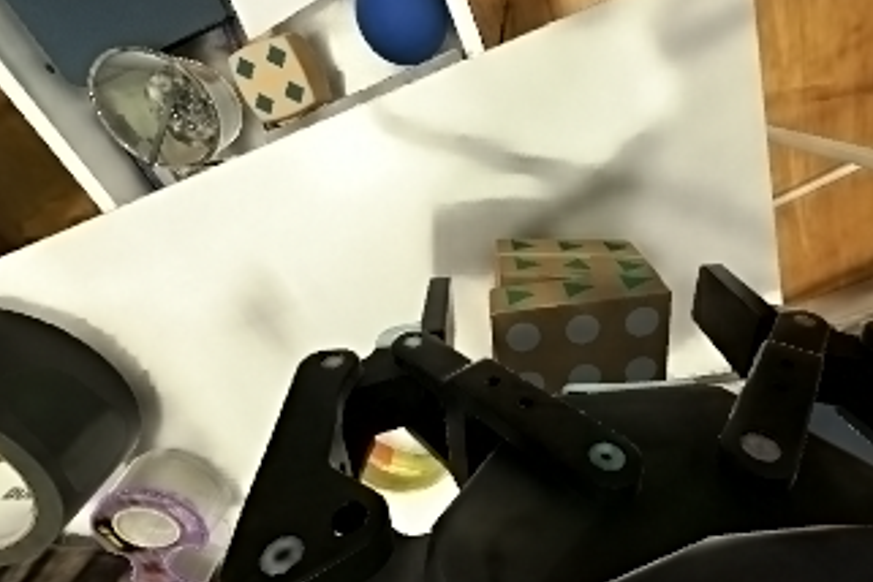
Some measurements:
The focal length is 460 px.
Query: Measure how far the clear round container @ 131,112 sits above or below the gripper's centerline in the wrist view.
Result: 1.4 inches up
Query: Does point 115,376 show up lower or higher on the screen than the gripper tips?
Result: Lower
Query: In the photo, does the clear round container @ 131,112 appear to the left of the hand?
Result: Yes
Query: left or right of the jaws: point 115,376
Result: Left
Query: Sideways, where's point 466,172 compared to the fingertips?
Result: 1.5 inches left
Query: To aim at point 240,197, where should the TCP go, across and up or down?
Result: 4.8 inches left, then 1.0 inches up
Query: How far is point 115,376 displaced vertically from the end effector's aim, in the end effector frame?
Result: 2.0 inches down
